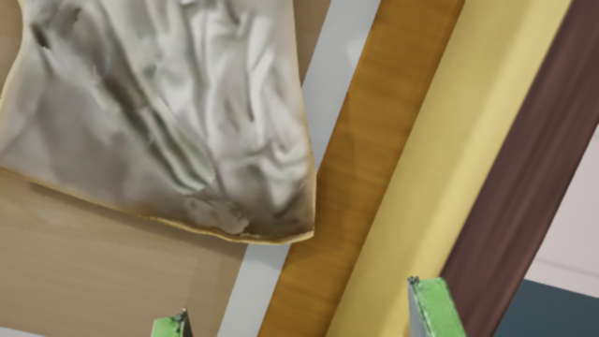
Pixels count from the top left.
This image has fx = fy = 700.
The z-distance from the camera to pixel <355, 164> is 31 centimetres.
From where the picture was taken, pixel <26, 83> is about 27 centimetres away.
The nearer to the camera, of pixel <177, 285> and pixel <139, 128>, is pixel <139, 128>.
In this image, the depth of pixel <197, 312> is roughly 34 centimetres.
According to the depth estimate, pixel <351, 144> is 30 centimetres from the camera.
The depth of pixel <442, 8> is 28 centimetres.
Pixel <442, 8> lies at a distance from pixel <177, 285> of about 18 centimetres.
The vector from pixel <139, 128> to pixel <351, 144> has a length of 9 centimetres.
